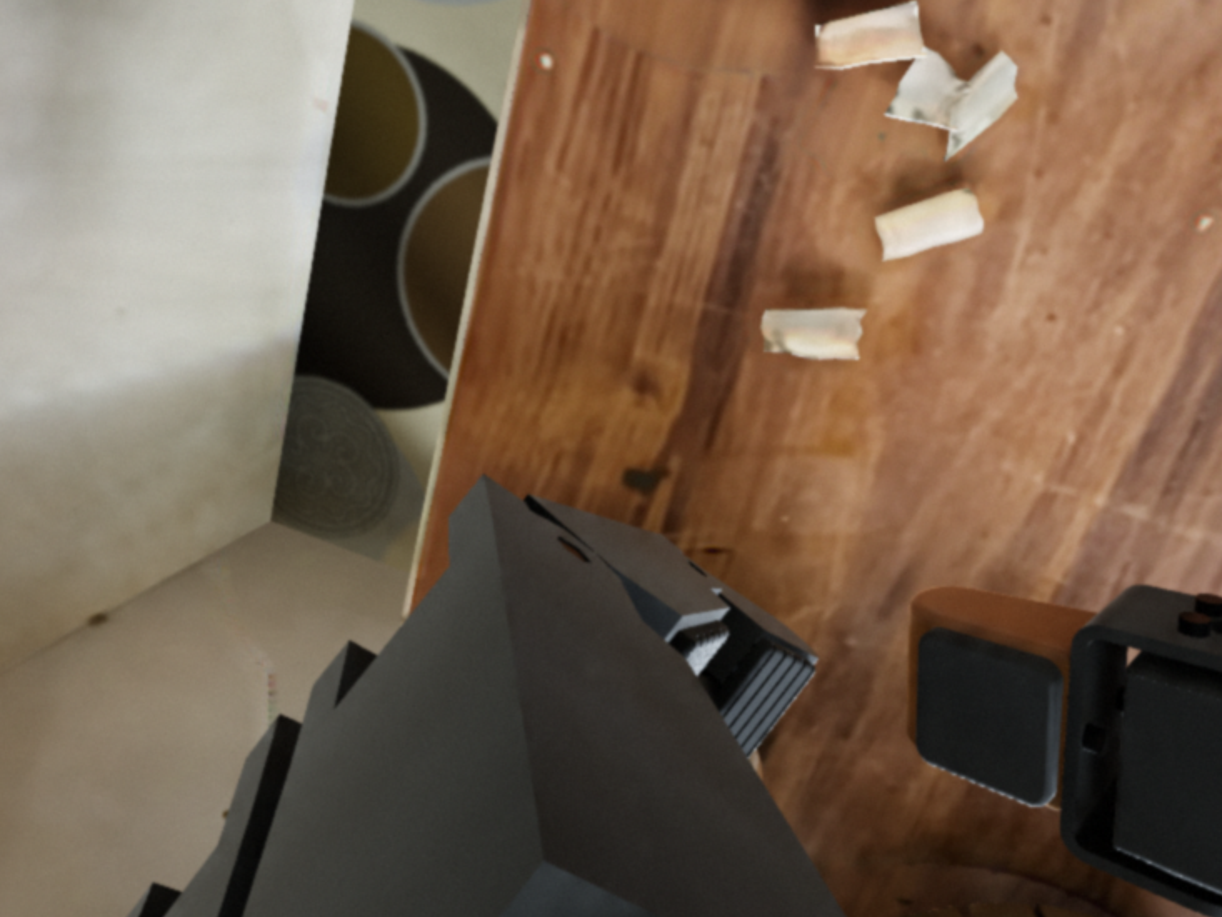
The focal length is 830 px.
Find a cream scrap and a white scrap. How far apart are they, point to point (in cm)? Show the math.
Cream scrap: at (832, 44), depth ≈ 16.8 cm
White scrap: at (972, 114), depth ≈ 16.5 cm
Offset across the image ≈ 3.1 cm
Depth offset = 16.8 - 16.5 = 0.3 cm
Distance = sqrt(offset across the image^2 + depth offset^2) = sqrt(3.1^2 + 0.3^2) = 3.1 cm
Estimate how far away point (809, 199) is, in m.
0.178
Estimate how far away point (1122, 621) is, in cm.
11.2
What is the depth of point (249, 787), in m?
0.072
